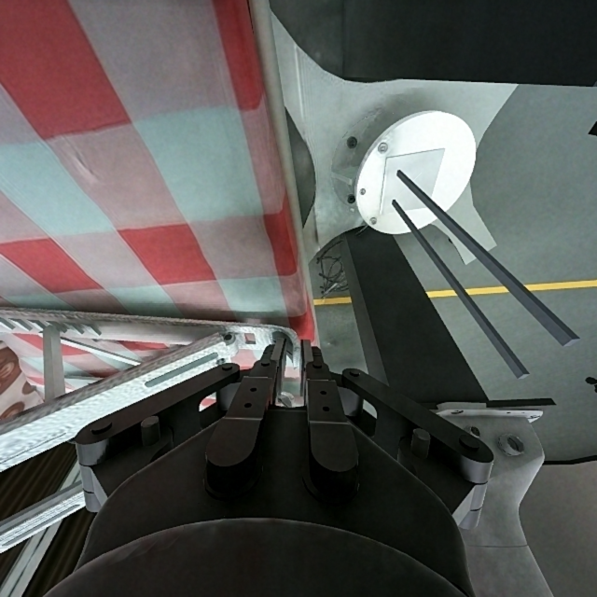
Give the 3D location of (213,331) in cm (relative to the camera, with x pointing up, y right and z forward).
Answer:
(-2.5, -6.4, 16.1)

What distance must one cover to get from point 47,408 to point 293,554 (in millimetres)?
163

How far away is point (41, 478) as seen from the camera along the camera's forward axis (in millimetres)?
540

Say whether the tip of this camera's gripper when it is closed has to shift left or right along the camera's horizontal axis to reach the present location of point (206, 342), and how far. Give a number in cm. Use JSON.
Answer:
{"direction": "left", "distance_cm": 5.8}

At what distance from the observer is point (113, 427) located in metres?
0.068

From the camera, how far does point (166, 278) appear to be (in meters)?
0.140

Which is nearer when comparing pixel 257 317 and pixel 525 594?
pixel 257 317

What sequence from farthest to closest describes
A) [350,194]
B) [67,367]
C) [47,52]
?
[350,194] → [67,367] → [47,52]

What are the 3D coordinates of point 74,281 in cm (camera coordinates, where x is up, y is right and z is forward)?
(1.2, -15.0, 14.4)

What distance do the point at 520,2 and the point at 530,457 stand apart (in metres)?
0.450

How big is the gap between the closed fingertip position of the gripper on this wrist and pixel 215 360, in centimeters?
5.6

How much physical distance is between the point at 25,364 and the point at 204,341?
23.9 centimetres

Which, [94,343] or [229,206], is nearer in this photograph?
[229,206]

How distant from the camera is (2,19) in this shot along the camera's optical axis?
6.4cm

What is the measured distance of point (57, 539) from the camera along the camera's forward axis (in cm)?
54.8

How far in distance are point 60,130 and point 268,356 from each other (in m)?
0.135

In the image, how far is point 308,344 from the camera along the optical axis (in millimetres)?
143

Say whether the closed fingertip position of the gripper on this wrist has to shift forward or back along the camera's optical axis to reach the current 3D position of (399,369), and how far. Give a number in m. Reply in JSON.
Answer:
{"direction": "forward", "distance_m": 0.225}

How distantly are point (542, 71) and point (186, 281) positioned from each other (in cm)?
20.7

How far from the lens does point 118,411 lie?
2.93 inches

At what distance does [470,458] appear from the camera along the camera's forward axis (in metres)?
0.063

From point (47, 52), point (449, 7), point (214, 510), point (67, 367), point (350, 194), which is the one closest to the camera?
point (214, 510)

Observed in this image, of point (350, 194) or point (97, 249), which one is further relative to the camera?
point (350, 194)

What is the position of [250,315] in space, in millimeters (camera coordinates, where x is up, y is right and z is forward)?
(-13, -37, 165)

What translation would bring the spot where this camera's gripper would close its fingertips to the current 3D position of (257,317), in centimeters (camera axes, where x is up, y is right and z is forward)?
(2.5, -2.8, 1.6)

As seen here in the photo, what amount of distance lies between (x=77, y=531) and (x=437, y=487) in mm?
984

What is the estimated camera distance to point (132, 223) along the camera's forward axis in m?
0.112
